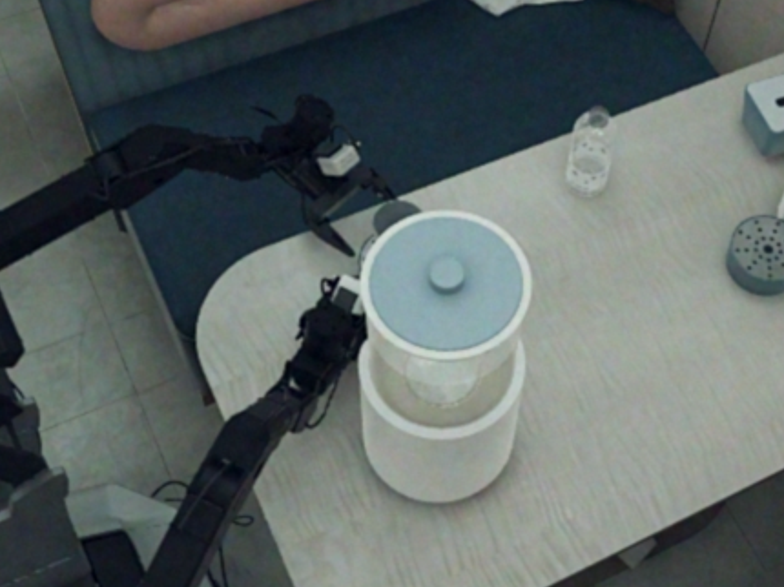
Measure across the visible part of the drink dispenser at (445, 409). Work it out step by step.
Actual size ≈ 19.7 cm
Edges: (361, 405), (517, 414)
Apparent size = sqrt((517 - 361)^2 + (414 - 405)^2) = 156 px
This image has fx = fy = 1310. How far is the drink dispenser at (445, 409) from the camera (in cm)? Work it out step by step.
Depth = focal length * actual size / apparent size = 1310 * 19.7 / 156 = 165.4 cm
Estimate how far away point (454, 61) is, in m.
2.59
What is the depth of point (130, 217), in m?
2.35
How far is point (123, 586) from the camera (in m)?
2.17
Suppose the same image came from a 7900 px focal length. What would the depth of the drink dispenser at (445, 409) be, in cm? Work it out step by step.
Depth = focal length * actual size / apparent size = 7900 * 19.7 / 156 = 997.6 cm
